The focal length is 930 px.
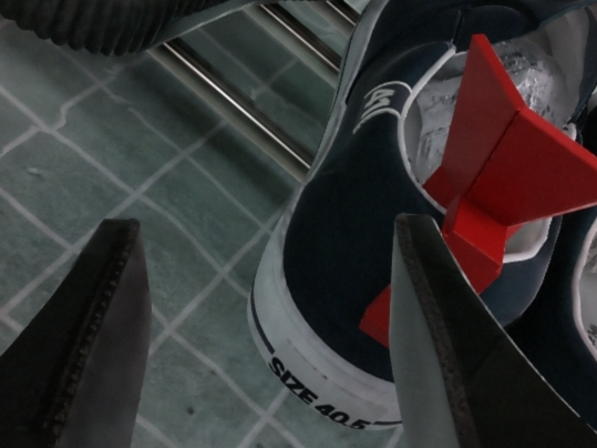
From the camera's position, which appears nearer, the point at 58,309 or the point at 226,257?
the point at 58,309

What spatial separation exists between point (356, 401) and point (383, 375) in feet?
0.036

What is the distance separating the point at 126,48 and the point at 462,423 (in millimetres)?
231

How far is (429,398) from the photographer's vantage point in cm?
12.1

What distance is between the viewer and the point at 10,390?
10.9 centimetres

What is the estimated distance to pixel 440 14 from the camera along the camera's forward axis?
0.329 meters

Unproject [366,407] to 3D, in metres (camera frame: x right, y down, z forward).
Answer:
(0.018, 0.049, 0.253)

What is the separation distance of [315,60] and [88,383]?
274 mm

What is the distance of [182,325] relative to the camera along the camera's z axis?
1.136 feet

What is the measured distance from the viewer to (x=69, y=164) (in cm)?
36.8

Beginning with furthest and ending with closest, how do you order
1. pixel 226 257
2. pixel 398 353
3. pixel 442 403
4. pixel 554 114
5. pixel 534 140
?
pixel 226 257
pixel 554 114
pixel 534 140
pixel 398 353
pixel 442 403

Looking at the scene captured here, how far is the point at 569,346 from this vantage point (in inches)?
9.09

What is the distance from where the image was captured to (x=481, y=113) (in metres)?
0.203

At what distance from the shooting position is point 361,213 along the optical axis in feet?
0.762

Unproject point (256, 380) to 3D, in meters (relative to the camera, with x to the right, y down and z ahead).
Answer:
(-0.016, 0.058, 0.349)

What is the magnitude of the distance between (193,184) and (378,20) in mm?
104

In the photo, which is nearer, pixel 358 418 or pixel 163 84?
pixel 358 418
